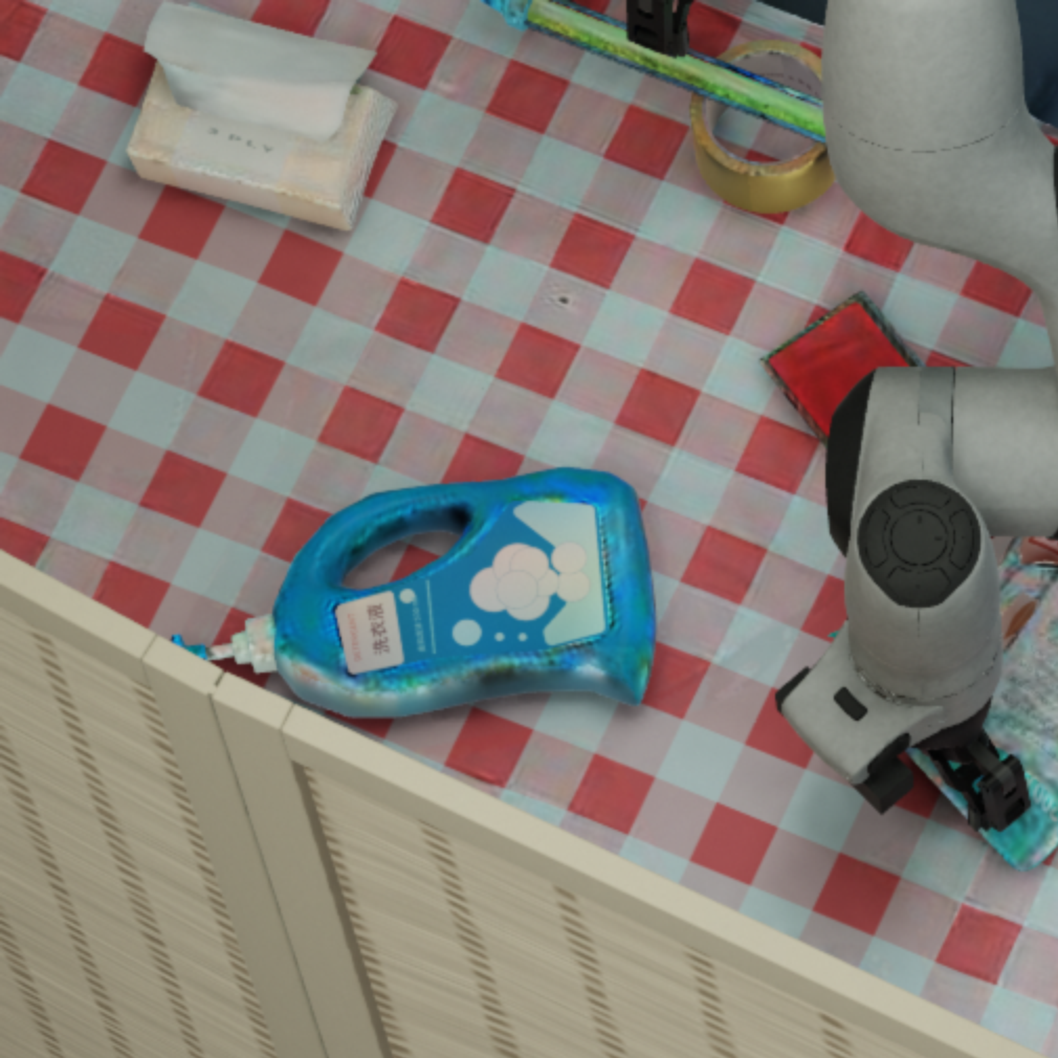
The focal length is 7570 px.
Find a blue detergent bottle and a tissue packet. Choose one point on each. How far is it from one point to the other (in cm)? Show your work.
Blue detergent bottle: pixel (568, 566), depth ~ 452.0 cm
Tissue packet: pixel (346, 153), depth ~ 462.8 cm
Gap across the image ~ 29.3 cm
Depth gap = 462.8 - 452.0 = 10.8 cm
Total distance = sqrt(gap across the image**2 + depth gap**2) = sqrt(29.3**2 + 10.8**2) = 31.2 cm
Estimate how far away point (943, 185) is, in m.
4.105
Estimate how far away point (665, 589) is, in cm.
456.4
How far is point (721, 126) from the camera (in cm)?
467.9
